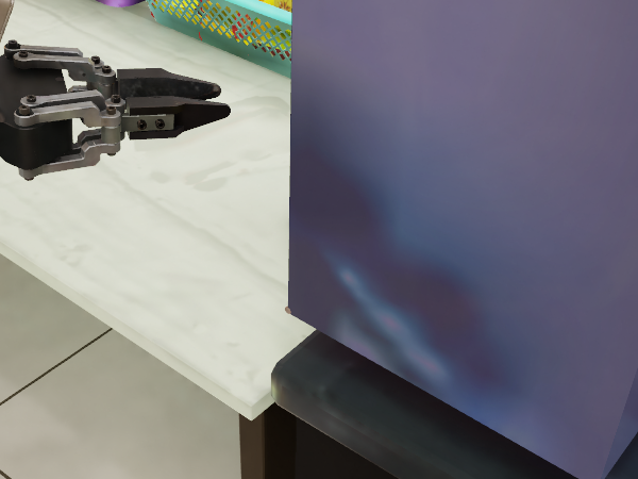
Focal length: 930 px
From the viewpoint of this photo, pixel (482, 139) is 43.9 cm away.
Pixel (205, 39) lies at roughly 105.8 cm from the camera.
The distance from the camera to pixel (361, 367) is 60.1 cm.
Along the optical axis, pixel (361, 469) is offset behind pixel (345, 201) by 11.9 cm.
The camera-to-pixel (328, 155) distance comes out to 51.2 cm.
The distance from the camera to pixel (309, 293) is 58.0 cm.
